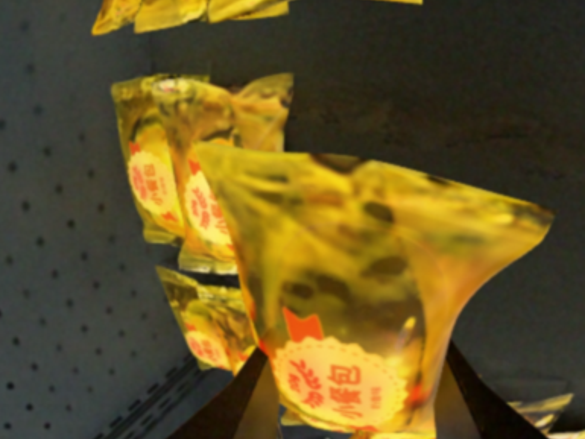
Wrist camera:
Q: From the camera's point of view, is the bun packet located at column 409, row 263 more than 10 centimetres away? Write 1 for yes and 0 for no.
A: 0
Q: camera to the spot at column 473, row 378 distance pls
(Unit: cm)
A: roughly 7.8 centimetres
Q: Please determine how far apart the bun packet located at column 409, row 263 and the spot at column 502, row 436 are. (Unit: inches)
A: roughly 1.7 inches
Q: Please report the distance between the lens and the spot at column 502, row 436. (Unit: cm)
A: roughly 5.8 centimetres
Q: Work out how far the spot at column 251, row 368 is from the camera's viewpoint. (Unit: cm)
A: roughly 9.2 centimetres
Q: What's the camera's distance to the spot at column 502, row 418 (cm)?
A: roughly 6.3 centimetres
